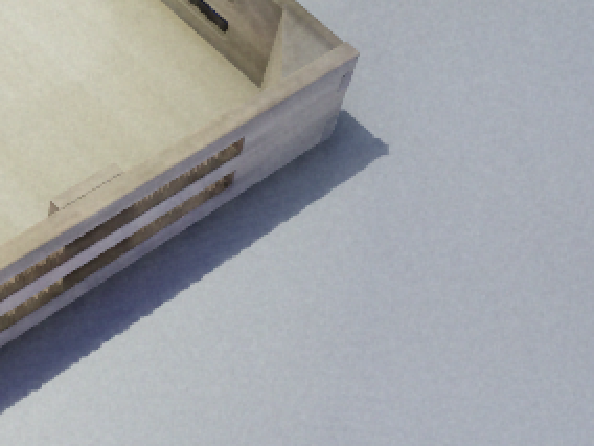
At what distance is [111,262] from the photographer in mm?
528

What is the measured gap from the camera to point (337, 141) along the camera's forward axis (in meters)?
0.610

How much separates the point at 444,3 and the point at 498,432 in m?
0.243

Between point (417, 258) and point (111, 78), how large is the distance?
0.153m

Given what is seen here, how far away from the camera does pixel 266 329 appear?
0.539 metres

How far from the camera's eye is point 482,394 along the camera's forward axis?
54.2 cm

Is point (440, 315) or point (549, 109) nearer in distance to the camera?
point (440, 315)

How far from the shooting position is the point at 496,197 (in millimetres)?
610

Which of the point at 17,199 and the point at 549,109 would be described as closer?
the point at 17,199

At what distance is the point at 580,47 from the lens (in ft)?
2.253

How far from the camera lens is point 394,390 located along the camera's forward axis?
0.534 m

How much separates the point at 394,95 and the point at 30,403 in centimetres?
23.3

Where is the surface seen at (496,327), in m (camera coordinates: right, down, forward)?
(0.082, 0.043, 0.564)

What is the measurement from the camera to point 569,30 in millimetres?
693

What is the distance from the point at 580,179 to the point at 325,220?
0.129 meters

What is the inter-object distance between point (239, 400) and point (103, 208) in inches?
3.50

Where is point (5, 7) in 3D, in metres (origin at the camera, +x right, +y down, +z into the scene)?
(-0.128, -0.094, 0.611)

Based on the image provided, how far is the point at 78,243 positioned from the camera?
50.4 cm

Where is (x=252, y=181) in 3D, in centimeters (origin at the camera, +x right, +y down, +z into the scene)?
(-1.9, -1.7, 57.7)

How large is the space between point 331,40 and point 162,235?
0.108 m
